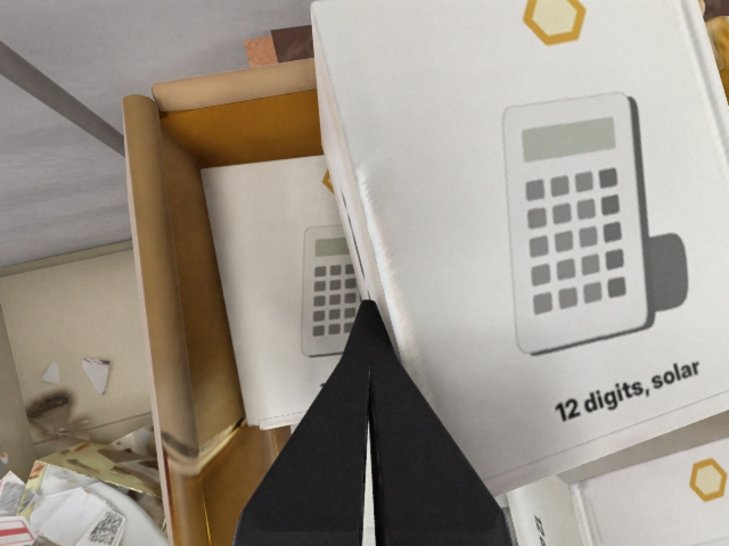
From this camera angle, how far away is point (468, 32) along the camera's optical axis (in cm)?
10.0

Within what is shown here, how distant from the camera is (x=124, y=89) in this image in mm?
420

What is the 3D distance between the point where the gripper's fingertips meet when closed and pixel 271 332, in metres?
0.075

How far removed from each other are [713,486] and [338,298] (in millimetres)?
215

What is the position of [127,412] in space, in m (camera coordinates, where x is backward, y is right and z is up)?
(-1.092, -0.792, -0.465)

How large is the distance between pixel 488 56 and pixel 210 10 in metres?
0.378

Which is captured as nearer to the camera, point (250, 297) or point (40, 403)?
point (250, 297)

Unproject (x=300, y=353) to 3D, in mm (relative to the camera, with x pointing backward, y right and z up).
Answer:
(-176, -35, -43)

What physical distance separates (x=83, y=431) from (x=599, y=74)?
1.509 metres

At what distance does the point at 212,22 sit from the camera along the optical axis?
0.357 metres

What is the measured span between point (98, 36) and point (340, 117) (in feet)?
1.369

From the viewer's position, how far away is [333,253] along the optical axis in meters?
0.181

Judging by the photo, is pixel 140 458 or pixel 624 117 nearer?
pixel 624 117

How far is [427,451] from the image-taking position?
6.3 cm

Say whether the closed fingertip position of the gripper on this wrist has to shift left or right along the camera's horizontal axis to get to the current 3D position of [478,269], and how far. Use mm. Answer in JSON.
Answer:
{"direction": "right", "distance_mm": 32}

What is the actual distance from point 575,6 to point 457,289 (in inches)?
3.92

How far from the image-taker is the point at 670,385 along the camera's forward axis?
0.333ft

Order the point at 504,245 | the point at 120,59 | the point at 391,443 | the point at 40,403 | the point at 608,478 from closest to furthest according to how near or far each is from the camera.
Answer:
1. the point at 391,443
2. the point at 504,245
3. the point at 608,478
4. the point at 120,59
5. the point at 40,403

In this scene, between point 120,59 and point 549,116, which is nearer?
point 549,116

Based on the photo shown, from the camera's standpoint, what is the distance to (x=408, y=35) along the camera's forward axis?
9.8 cm

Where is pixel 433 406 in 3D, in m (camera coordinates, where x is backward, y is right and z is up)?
(-0.092, 0.019, -0.038)

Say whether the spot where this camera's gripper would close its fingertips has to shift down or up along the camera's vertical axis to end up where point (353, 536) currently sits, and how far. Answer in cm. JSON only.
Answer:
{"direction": "down", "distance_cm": 2.6}

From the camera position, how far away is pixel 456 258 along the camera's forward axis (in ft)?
0.314

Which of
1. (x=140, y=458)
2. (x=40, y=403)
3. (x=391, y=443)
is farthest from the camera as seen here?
(x=40, y=403)

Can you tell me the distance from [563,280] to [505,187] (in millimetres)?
33

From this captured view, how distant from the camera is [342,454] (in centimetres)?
6.2

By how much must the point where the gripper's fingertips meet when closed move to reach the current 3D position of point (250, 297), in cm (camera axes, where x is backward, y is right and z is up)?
(-5.3, -6.3, 0.1)
